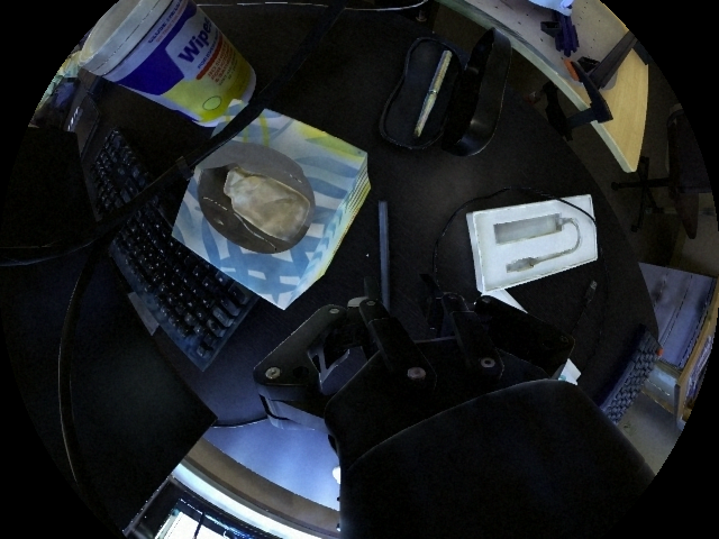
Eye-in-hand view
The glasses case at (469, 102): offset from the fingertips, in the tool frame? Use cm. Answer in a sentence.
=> It's 10.4 centimetres to the right, 17.3 centimetres up and 10.9 centimetres forward in the gripper's frame.
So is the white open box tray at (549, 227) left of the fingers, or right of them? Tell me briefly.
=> Right, that's it.
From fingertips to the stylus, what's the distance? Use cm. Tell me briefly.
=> Looks like 9.9 centimetres.
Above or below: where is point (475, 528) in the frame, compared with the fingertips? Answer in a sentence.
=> Point (475, 528) appears below the fingertips in the frame.
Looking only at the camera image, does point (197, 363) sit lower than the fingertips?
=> Yes.
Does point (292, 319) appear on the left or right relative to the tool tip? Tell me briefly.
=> Confirmed: left.
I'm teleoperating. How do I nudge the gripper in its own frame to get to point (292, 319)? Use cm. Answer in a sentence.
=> Move 10.2 centimetres to the left, 8.7 centimetres down and 10.4 centimetres forward.
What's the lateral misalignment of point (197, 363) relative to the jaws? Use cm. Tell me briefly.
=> Should be 24.5 centimetres to the left.
